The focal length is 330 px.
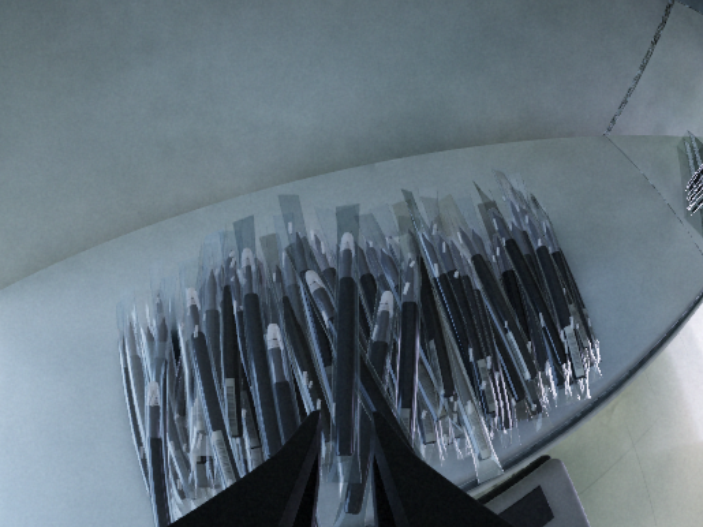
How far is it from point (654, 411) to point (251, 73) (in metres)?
2.008

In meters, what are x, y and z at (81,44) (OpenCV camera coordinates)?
(-0.164, -0.136, 0.118)

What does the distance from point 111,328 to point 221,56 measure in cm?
21.4

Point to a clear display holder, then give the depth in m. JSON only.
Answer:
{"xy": [691, 157], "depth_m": 0.352}

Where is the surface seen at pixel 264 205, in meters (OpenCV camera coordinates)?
(-0.075, -0.050, 0.270)

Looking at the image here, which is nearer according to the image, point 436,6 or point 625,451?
point 436,6

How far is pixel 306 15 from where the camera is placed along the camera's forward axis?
0.552 feet

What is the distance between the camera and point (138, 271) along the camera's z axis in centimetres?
23.2

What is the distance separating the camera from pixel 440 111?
0.274m

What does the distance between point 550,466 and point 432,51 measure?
4.001ft

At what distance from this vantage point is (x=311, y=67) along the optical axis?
203 mm

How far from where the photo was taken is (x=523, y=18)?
200 millimetres

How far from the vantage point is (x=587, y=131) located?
1.188 ft

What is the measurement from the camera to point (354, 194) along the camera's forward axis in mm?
277

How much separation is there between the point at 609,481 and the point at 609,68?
5.146ft

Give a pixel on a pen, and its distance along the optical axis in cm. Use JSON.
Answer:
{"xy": [161, 520], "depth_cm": 11.6}

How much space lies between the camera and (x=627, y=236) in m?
0.263

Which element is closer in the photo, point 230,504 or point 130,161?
point 230,504
